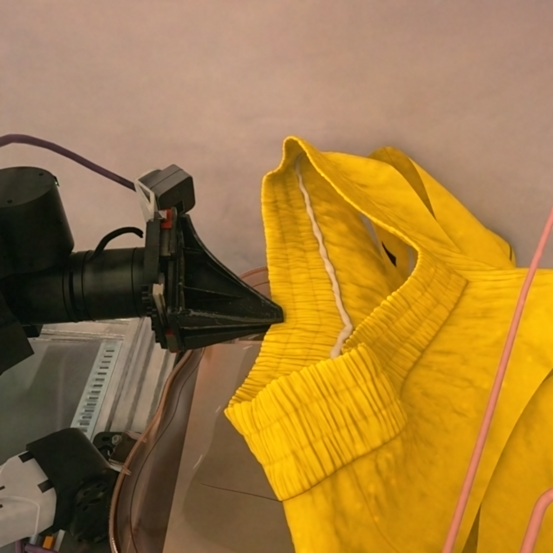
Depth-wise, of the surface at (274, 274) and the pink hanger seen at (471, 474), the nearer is the pink hanger seen at (471, 474).
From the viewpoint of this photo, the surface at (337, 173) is 0.416 m away.
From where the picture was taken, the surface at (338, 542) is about 0.220 m away.
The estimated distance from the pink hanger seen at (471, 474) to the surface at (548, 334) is 0.153 m.
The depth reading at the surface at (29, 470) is 0.455 m.
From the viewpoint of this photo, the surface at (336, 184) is 0.379 m away.
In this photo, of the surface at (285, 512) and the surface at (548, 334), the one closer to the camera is the surface at (285, 512).
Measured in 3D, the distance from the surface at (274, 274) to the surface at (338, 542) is 0.216 m.
